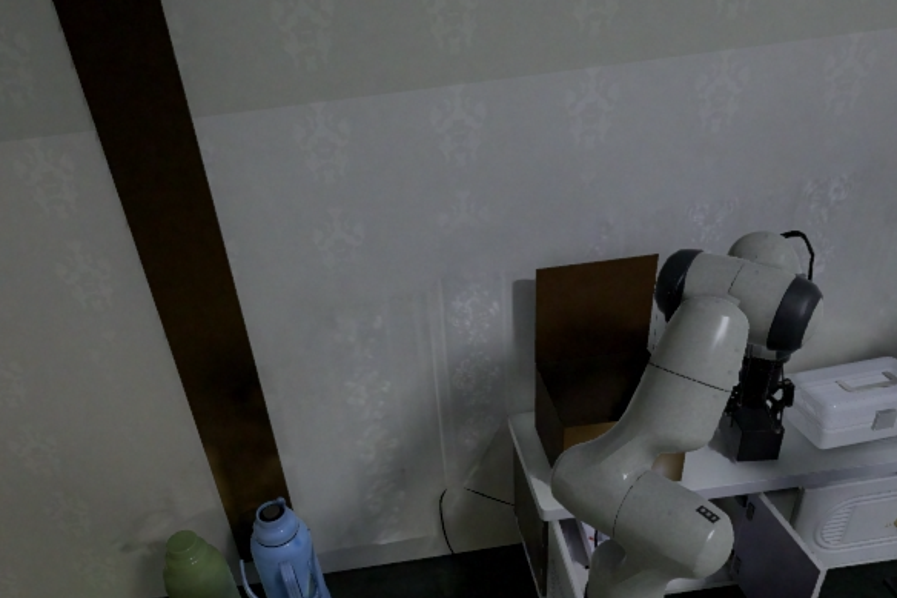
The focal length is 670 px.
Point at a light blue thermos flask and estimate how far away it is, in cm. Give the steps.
Position in the image: (295, 560)
Edges: (242, 582), (317, 559)
Size in the image = √((317 − 242)² + (582 − 559)²) = 78 px
True size ≈ 19.0 cm
Depth = focal length × true size / size in the image = 670 × 19.0 / 78 = 163.2 cm
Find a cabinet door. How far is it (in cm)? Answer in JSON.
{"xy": [777, 589], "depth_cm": 143.8}
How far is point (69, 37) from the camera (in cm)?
116.0
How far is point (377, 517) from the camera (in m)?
1.841
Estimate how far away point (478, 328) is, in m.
1.562
